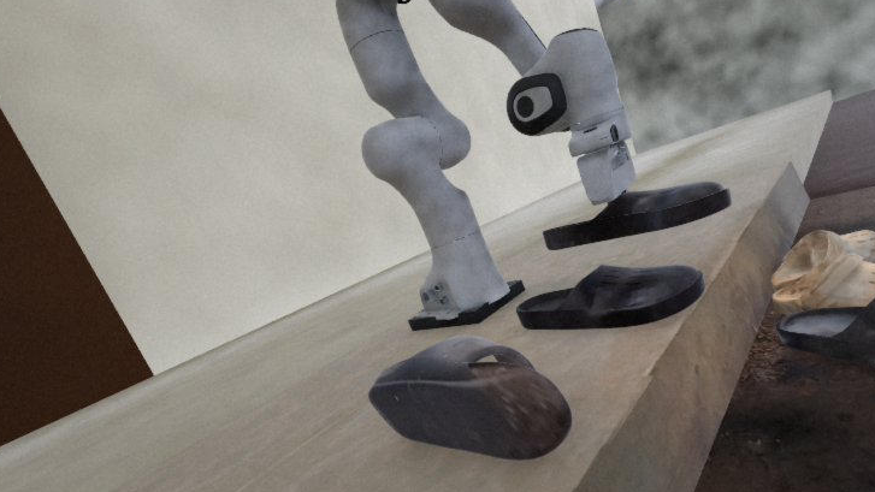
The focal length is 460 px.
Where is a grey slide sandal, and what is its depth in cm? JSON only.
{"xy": [494, 397], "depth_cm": 37.0}
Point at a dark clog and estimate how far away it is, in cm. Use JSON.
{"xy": [640, 209], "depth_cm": 65.7}
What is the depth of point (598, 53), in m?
0.664
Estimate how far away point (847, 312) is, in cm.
65.5
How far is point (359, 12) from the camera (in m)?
0.800
